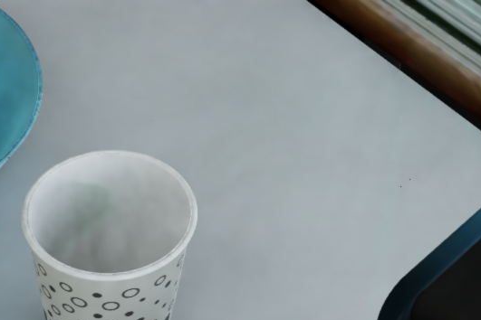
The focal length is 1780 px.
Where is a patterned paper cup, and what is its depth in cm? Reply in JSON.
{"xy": [90, 269], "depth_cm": 94.5}
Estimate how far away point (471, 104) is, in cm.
111.7
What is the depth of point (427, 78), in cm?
113.6
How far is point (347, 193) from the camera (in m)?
1.042
